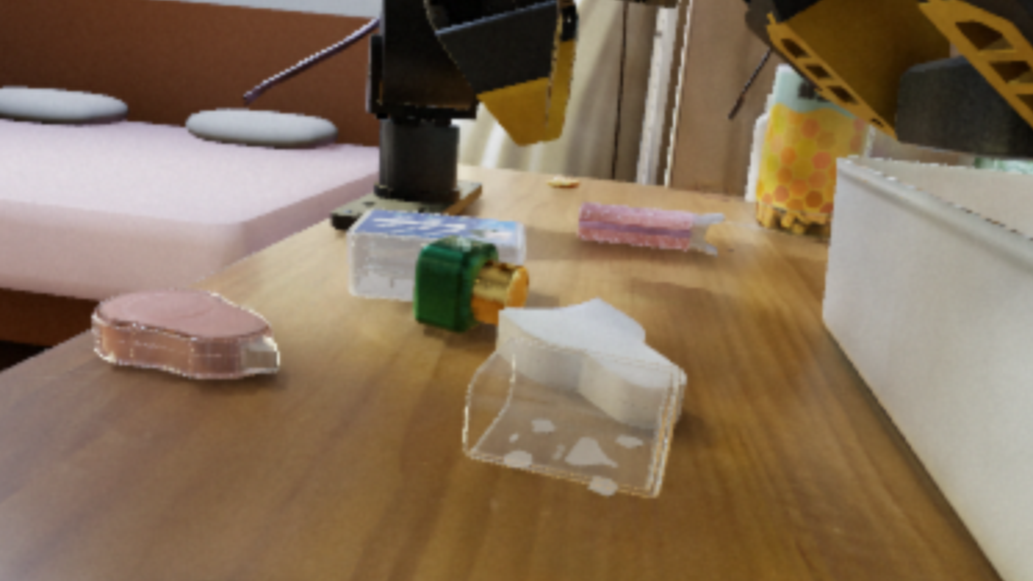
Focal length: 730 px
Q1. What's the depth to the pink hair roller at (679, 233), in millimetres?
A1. ~533 mm.

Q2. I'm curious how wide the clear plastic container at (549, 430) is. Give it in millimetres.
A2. ~62 mm.

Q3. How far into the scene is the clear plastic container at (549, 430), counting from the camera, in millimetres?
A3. ~216 mm.

